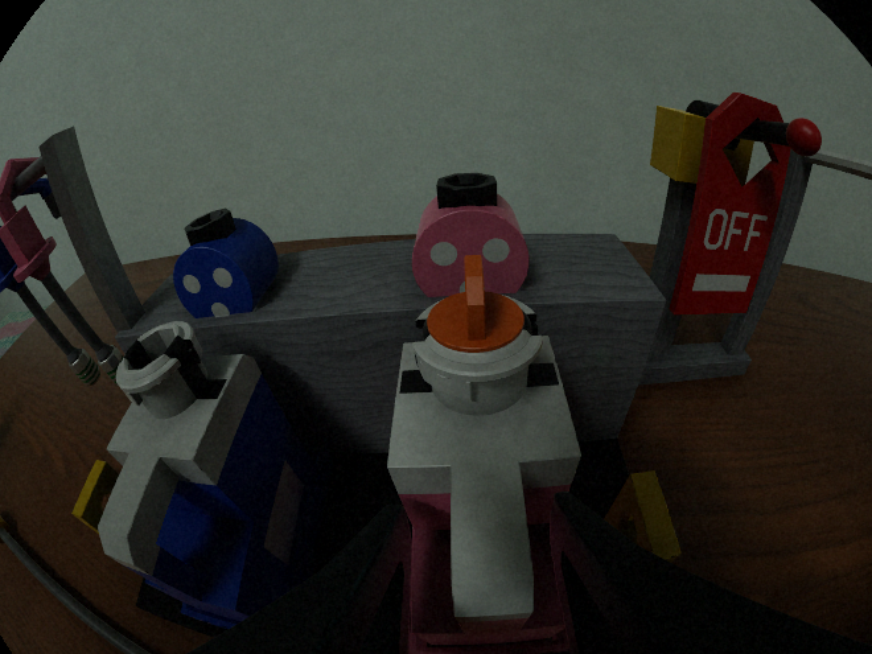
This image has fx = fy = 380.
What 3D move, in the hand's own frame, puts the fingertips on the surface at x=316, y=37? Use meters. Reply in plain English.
The fingertips will meet the surface at x=316, y=37 after a gripper-frame move of 0.14 m to the left, 0.26 m up and 0.28 m forward.

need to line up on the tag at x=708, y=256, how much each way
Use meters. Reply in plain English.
About 0.10 m to the right and 0.06 m up.

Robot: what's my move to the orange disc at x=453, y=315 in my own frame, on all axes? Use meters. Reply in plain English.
Move 0.01 m to the left, 0.05 m up and 0.02 m forward.

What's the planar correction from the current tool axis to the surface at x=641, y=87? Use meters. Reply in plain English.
0.16 m to the right and 0.20 m up.

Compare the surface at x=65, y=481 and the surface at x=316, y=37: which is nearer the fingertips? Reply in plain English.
Closest is the surface at x=65, y=481.

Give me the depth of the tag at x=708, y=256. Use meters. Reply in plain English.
Approximately 0.13 m.

